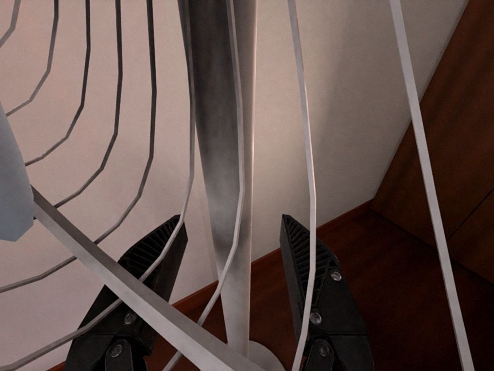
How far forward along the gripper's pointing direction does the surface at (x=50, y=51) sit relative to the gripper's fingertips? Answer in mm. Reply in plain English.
To be level with the surface at (x=50, y=51), the gripper must still advance 26 mm.

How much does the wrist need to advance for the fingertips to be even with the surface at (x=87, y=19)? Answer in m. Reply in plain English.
The gripper's remaining advance to be level with the surface at (x=87, y=19) is 0.01 m.

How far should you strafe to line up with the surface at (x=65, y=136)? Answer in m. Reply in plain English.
I need to move sideways to line up with the surface at (x=65, y=136), and the move is 0.11 m left.

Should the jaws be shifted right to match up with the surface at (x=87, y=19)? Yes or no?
no

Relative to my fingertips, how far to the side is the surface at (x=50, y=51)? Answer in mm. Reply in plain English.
Measured left/right from the fingertips, the surface at (x=50, y=51) sits 108 mm left.

